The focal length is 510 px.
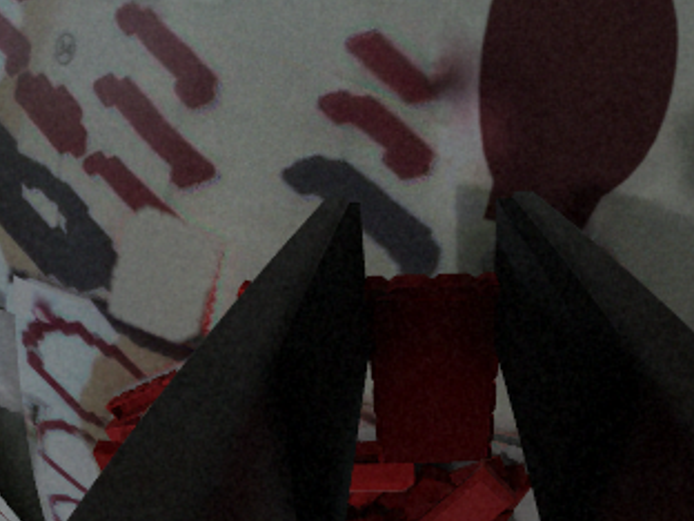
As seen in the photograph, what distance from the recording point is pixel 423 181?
132 mm

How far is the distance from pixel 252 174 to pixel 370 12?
53mm

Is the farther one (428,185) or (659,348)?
(428,185)

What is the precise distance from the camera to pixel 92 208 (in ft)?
0.47

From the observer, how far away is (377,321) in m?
0.09

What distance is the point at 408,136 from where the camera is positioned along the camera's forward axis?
12.8 cm

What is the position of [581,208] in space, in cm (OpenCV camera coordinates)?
(6.5, -1.5, 13.0)

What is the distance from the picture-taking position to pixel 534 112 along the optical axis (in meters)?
0.12

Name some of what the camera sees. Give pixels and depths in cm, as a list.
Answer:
- red brick (421,408): 9.2 cm

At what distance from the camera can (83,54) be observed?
12.7cm

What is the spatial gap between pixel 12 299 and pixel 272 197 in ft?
0.35

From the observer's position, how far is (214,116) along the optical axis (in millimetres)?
131

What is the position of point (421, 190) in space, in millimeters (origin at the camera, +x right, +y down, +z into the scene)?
(20, -19, 133)

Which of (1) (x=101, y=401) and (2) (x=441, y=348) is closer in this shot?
(2) (x=441, y=348)

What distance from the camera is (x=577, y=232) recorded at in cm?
6.1

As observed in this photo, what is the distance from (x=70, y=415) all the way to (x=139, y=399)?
4.0 centimetres

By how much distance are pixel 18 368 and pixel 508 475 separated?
7.39 inches
